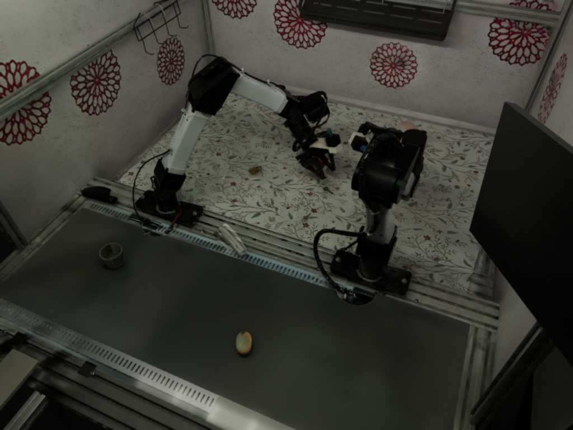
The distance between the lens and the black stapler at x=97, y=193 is 1.33m.
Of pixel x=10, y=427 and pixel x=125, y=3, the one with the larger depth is pixel x=125, y=3.
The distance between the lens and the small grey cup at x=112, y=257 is 1.21m.
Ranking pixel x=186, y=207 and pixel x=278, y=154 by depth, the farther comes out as pixel x=278, y=154.
